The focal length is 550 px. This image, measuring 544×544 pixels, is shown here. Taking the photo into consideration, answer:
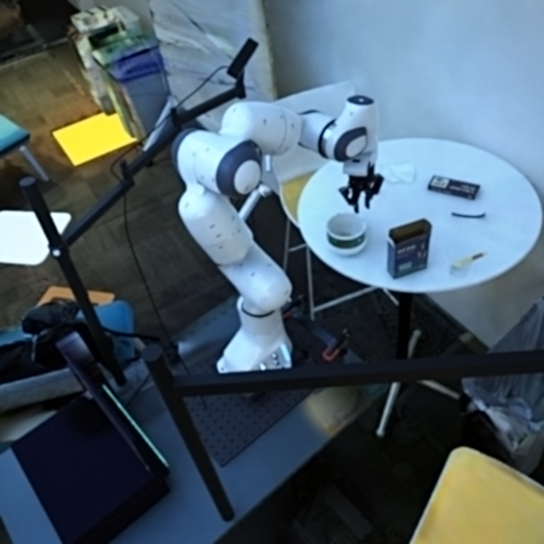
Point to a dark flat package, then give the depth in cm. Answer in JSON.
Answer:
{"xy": [469, 194], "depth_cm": 176.7}

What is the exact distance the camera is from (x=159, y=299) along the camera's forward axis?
122.11 inches

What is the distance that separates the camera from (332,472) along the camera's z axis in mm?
2286

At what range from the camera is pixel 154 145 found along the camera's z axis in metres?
1.490

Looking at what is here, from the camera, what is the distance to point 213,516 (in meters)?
1.337

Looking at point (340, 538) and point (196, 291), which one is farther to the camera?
point (196, 291)

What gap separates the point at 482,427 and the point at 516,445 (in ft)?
0.389

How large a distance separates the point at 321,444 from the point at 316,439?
0.84 inches

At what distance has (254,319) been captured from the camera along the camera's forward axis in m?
1.417

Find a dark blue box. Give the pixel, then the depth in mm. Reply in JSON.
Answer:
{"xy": [405, 237], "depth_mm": 1534}

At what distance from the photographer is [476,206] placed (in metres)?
1.753

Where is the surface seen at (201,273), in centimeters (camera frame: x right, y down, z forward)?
(-40.7, 0.7, 320.7)

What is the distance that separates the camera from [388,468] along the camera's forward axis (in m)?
2.267

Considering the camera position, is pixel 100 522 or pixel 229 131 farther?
pixel 100 522

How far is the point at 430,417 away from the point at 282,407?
44.68 inches

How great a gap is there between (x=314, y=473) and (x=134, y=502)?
1138 mm

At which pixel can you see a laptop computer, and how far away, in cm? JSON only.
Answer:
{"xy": [76, 486], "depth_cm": 129.9}

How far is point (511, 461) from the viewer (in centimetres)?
171.9

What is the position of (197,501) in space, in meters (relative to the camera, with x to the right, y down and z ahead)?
(-0.184, 0.569, 1.367)

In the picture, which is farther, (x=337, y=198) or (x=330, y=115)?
(x=330, y=115)
